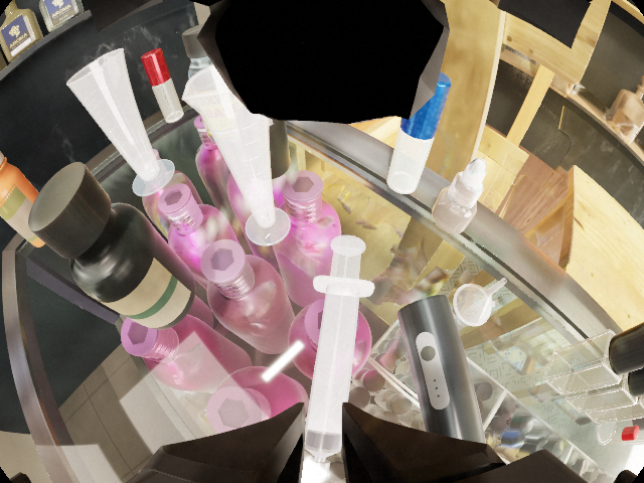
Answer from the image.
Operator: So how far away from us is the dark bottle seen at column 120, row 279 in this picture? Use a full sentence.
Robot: Measured from the camera, the dark bottle seen at column 120, row 279 is 0.096 meters away.
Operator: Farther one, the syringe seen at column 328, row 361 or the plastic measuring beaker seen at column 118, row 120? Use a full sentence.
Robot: Of the syringe seen at column 328, row 361 and the plastic measuring beaker seen at column 118, row 120, the more remote from the camera is the plastic measuring beaker.
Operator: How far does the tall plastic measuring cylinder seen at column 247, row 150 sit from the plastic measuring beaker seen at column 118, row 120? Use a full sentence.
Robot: Measured point to point, the plastic measuring beaker seen at column 118, row 120 and the tall plastic measuring cylinder seen at column 247, row 150 are 0.130 meters apart.
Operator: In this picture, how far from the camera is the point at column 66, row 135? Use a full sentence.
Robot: From the lens, the point at column 66, row 135 is about 0.410 meters away.
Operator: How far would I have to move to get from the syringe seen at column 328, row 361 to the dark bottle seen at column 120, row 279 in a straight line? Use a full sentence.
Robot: The segment joining the syringe seen at column 328, row 361 and the dark bottle seen at column 120, row 279 has a length of 0.098 meters.
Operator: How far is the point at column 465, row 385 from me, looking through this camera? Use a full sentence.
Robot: Looking through the camera, the point at column 465, row 385 is about 0.104 meters away.
